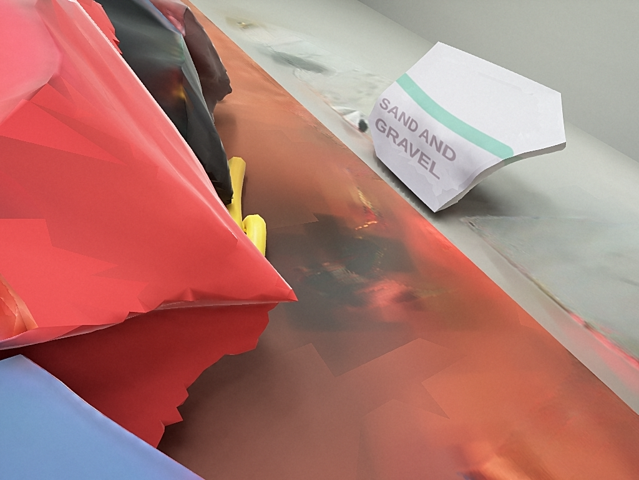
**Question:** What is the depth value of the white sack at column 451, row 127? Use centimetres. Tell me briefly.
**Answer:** Estimated at 86.6 cm.

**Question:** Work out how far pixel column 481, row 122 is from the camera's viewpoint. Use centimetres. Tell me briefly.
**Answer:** Depth: 86.0 cm.

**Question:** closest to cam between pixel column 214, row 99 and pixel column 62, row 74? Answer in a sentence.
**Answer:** I'd say pixel column 62, row 74.

